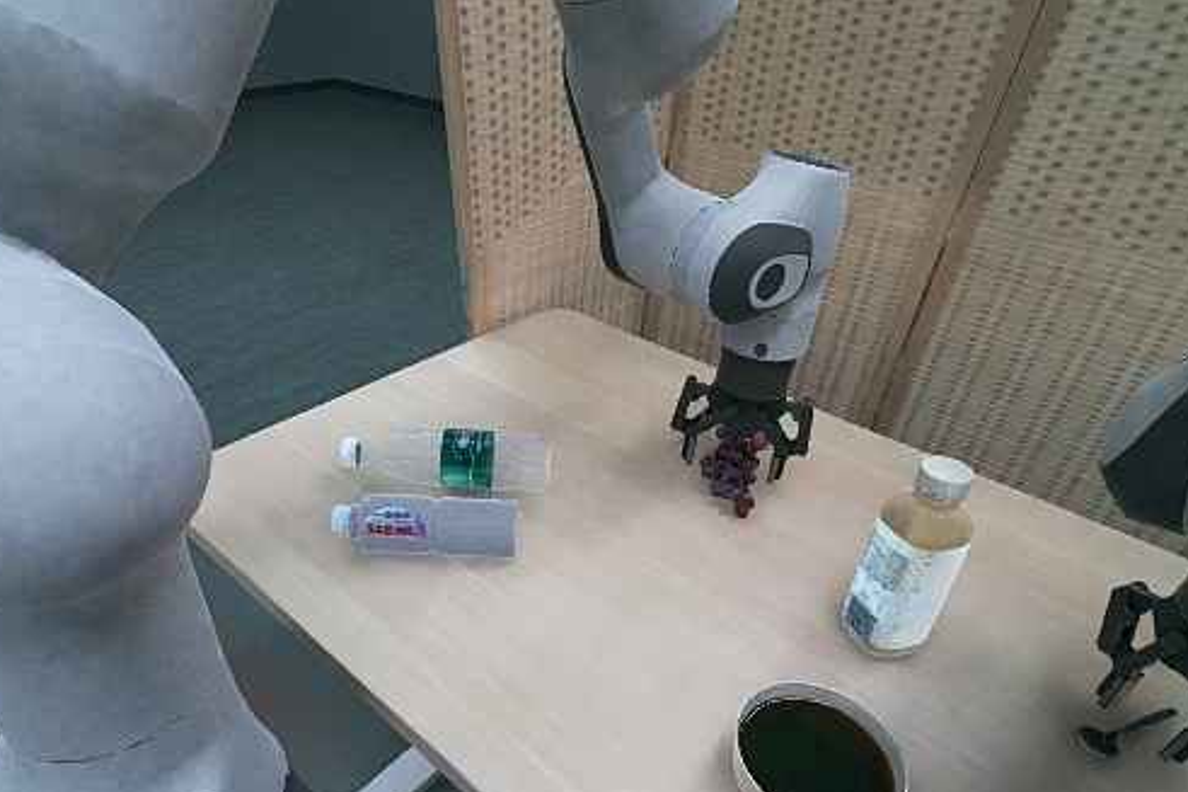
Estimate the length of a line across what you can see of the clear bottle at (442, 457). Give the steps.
True size ≈ 20.9 cm
Edge pixels: (355, 452), (549, 464)
Size in the image = sqrt((549 - 355)^2 + (464 - 452)^2) = 194 px
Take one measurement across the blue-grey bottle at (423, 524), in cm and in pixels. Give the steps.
True size ≈ 16.3 cm
Edge pixels: (348, 521), (517, 529)
Size in the image = sqrt((517 - 348)^2 + (529 - 521)^2) = 169 px
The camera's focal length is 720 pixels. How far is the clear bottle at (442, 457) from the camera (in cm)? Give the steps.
Depth = focal length * true size / size in the image = 720 * 20.9 / 194 = 77.6 cm
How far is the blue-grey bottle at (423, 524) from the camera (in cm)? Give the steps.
Depth = focal length * true size / size in the image = 720 * 16.3 / 169 = 69.4 cm
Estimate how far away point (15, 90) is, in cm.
23.3
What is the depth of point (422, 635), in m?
0.63
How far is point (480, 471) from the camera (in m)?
0.76
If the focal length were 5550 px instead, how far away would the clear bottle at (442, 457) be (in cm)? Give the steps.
Depth = focal length * true size / size in the image = 5550 * 20.9 / 194 = 597.9 cm
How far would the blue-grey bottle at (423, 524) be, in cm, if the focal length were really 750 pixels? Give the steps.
Depth = focal length * true size / size in the image = 750 * 16.3 / 169 = 72.3 cm
